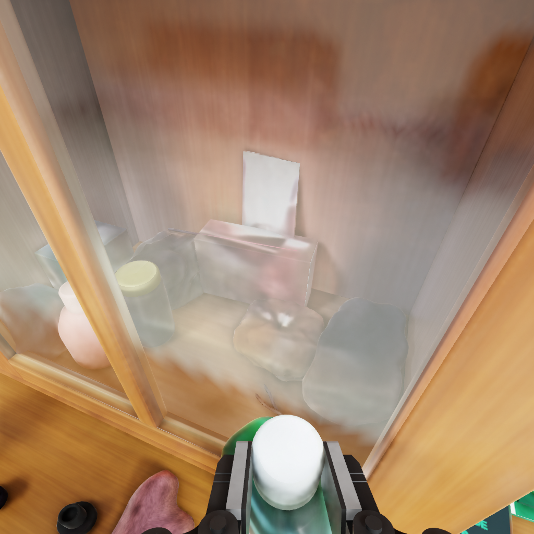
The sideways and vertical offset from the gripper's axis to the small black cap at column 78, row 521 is 19 centimeters left and 17 centimeters down.
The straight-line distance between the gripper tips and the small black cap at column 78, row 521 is 30 centimeters.
